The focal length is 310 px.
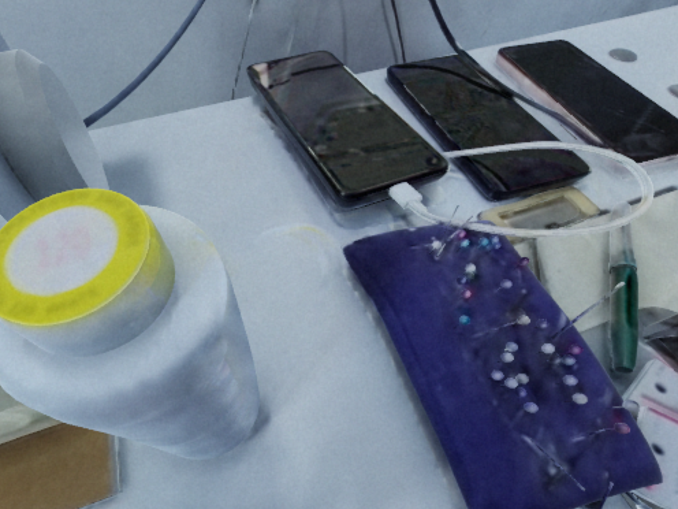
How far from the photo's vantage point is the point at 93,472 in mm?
96

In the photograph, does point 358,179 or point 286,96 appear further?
point 286,96

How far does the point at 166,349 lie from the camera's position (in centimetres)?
4.4

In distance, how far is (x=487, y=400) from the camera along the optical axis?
12.1 centimetres

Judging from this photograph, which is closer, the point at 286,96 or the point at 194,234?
the point at 194,234

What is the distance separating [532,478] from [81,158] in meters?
0.195

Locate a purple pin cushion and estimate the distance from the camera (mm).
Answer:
(495, 330), 140 mm

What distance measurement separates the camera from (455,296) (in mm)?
149

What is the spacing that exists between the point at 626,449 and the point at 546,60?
33.2 cm

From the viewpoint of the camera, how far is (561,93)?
0.323m

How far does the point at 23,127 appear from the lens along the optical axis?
0.086m

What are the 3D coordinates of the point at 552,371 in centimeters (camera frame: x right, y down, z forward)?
(7.5, 4.7, 13.2)

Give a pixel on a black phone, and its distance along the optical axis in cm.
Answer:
[369, 148], 23.0 cm

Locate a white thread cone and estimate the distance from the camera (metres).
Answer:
[99,308], 0.036 metres

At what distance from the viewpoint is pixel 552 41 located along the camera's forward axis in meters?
0.380

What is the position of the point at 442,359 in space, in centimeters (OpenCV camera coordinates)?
(3.7, 4.5, 13.2)

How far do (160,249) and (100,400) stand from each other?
1.00 inches

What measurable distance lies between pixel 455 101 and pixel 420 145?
0.085 m

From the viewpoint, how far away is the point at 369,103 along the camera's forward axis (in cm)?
26.2

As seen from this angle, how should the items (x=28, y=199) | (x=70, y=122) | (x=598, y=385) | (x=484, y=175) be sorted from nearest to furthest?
(x=28, y=199)
(x=70, y=122)
(x=598, y=385)
(x=484, y=175)
